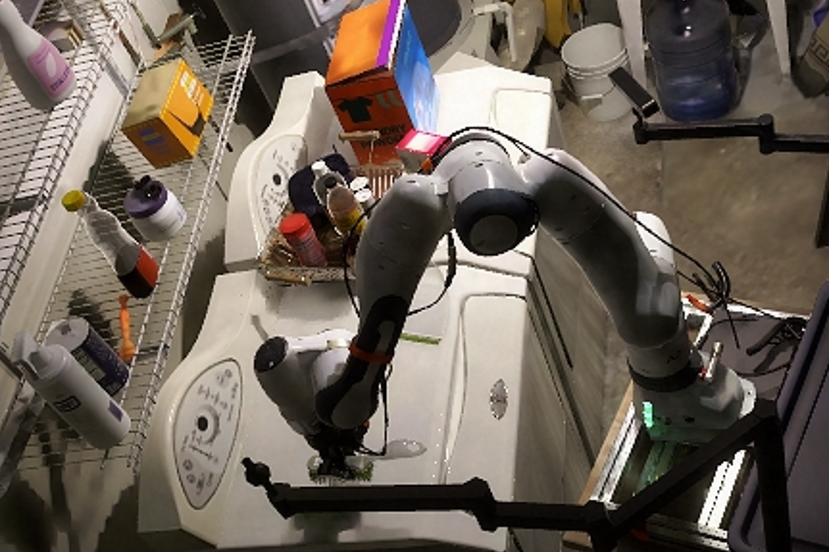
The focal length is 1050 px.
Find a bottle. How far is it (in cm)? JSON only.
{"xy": [135, 279], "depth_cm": 198.2}
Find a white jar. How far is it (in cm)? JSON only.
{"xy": [164, 220], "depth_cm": 208.6}
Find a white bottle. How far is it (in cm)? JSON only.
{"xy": [18, 39], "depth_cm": 171.8}
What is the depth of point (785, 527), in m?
1.442
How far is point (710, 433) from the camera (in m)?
1.873
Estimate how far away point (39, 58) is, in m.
1.742
